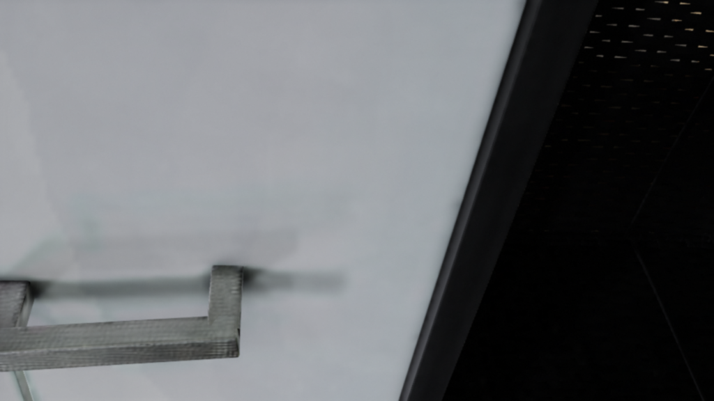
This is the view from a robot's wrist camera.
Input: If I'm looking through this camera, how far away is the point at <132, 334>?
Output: approx. 0.274m
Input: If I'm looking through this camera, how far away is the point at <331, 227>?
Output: approx. 0.283m
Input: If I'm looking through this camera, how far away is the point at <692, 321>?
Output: approx. 0.517m
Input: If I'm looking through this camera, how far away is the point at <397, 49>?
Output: approx. 0.229m
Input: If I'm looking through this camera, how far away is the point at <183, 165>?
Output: approx. 0.256m
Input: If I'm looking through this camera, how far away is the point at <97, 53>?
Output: approx. 0.223m
